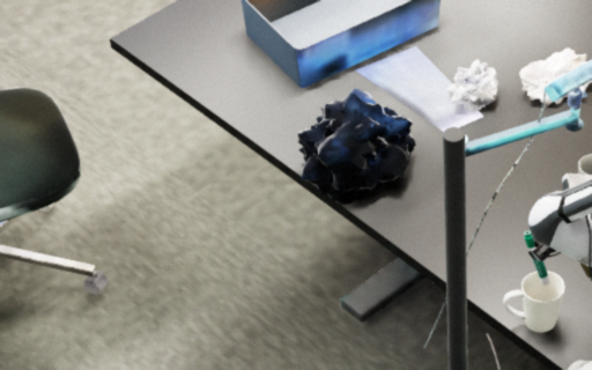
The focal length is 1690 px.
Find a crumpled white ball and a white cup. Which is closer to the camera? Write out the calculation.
Crumpled white ball: at (476, 83), depth ≈ 395.4 cm
White cup: at (540, 318), depth ≈ 344.5 cm
Compare the depths: 344.5 < 395.4
Closer to the camera: white cup
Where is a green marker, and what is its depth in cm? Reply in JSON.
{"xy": [542, 269], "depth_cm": 340.1}
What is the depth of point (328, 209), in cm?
480.8
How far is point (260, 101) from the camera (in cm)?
404.9
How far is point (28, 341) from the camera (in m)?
4.501
